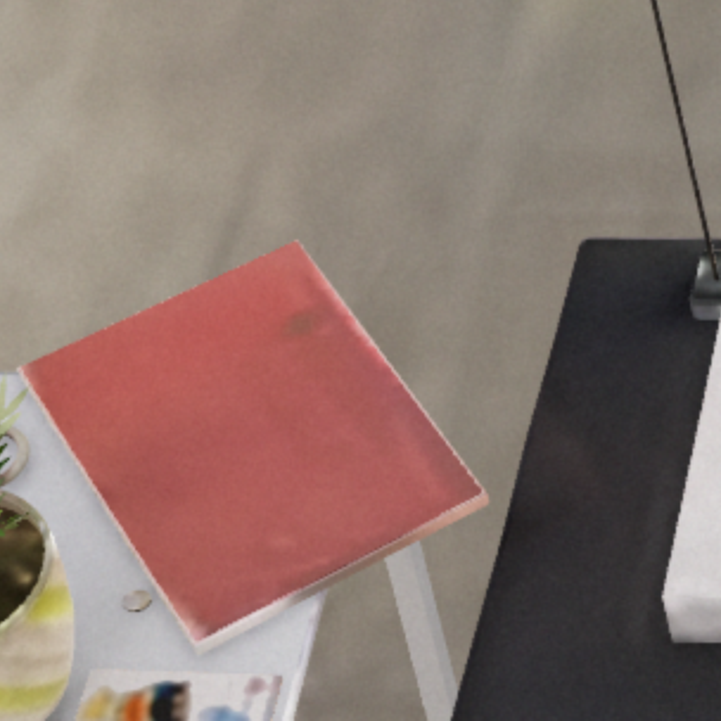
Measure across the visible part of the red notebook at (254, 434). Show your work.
Physical size ~ 26.4 cm
Edge pixels: (106, 512), (391, 364)
Apparent size = sqrt((391 - 106)**2 + (512 - 364)**2) = 321 px
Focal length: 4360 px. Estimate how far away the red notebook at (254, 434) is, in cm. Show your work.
Distance = focal length * physical size / apparent size = 4360 * 26.4 / 321 = 358.6 cm
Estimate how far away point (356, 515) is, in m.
3.476
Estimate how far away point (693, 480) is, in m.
3.441
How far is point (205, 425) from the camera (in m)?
3.577
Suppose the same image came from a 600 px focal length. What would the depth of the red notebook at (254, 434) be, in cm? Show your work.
Distance = focal length * physical size / apparent size = 600 * 26.4 / 321 = 49.3 cm
